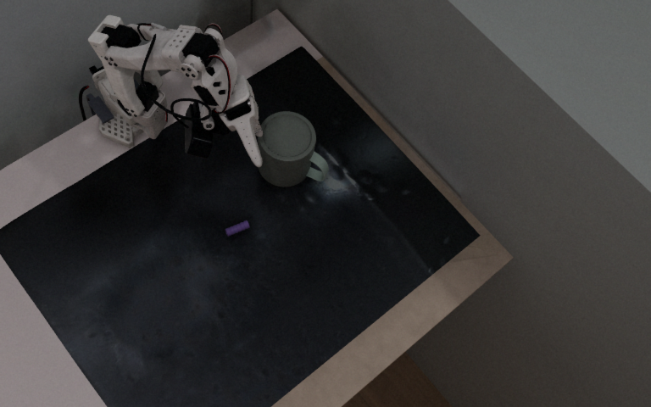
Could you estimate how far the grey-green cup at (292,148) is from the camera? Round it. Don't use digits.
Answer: ninety-nine centimetres
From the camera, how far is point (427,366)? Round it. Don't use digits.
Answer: one hundred sixty-seven centimetres
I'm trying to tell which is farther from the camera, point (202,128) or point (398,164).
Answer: point (398,164)
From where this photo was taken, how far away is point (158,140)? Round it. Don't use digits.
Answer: one hundred eight centimetres
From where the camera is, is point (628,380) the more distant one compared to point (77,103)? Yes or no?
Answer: no
